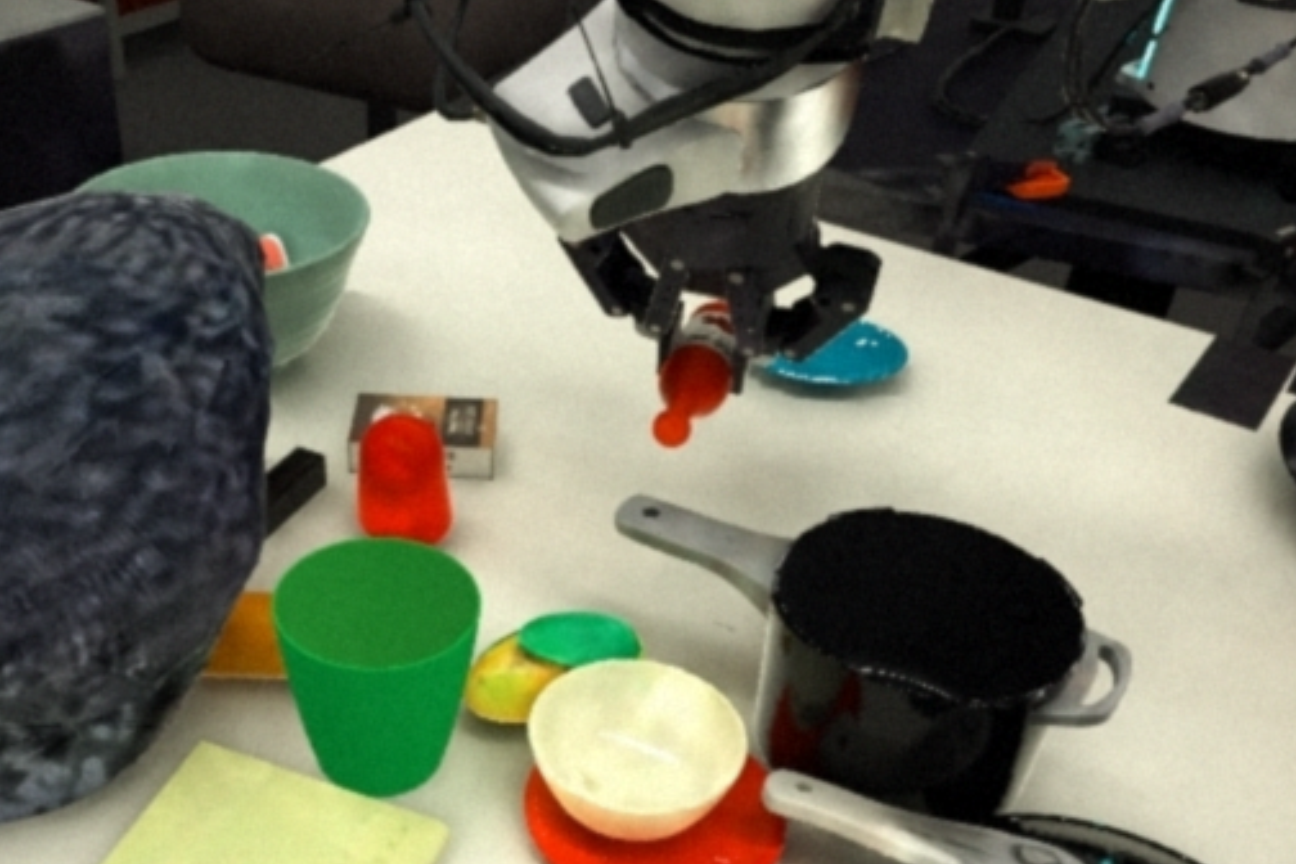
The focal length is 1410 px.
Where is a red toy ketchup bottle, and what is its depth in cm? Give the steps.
Position in the image: (711, 358)
Endpoints: (666, 360), (730, 392)
Apparent size = √((730 - 666)² + (392 - 360)²) = 72 px
Actual size ≈ 3.3 cm
Distance from the camera = focal length × actual size / apparent size = 1410 × 3.3 / 72 = 64.6 cm
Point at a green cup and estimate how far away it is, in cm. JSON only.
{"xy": [376, 644], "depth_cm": 57.3}
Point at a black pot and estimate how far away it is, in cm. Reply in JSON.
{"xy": [924, 631], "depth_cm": 59.8}
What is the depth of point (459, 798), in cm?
55.1
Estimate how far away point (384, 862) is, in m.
0.51
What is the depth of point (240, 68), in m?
2.12
